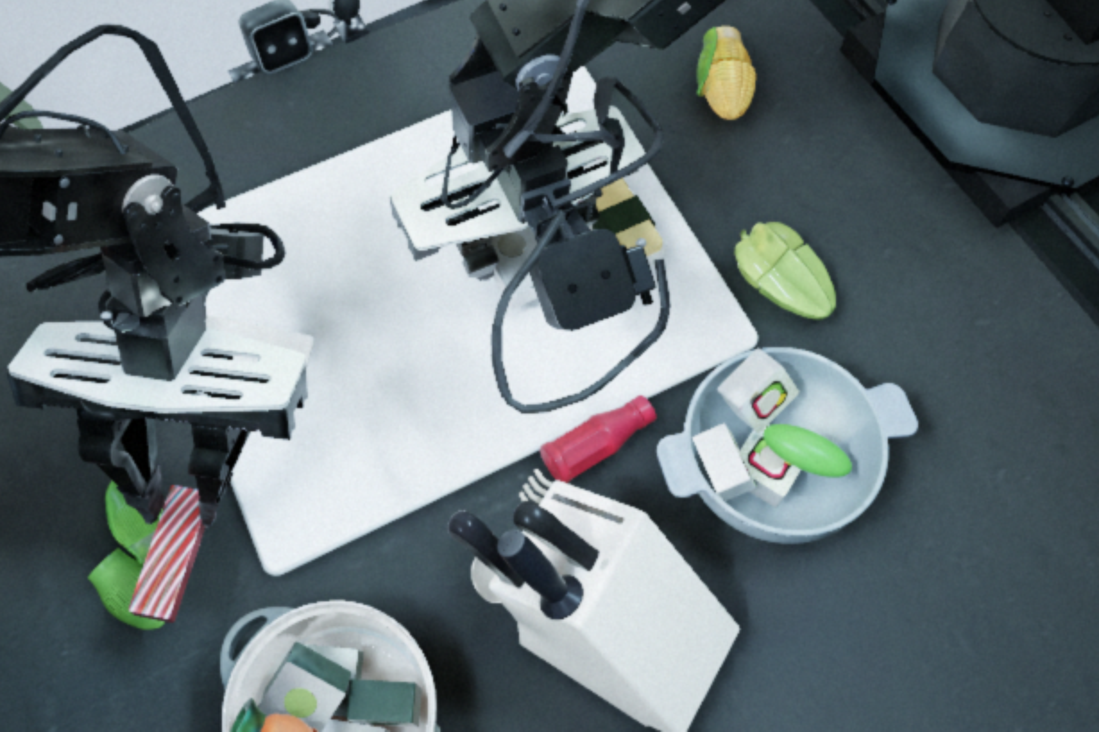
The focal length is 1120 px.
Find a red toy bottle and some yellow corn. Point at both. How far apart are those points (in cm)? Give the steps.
Red toy bottle: at (616, 426), depth ~ 71.3 cm
Yellow corn: at (731, 88), depth ~ 82.2 cm
Offset in the image plane ~ 25.5 cm
Depth offset = 82.2 - 71.3 = 10.9 cm
Distance = sqrt(offset in the image plane**2 + depth offset**2) = sqrt(25.5**2 + 10.9**2) = 27.7 cm
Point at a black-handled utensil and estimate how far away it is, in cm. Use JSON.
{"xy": [545, 578], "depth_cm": 53.8}
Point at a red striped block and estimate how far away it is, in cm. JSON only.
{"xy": [163, 573], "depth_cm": 63.6}
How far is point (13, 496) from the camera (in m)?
0.729
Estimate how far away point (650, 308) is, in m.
0.772
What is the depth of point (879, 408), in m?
0.682
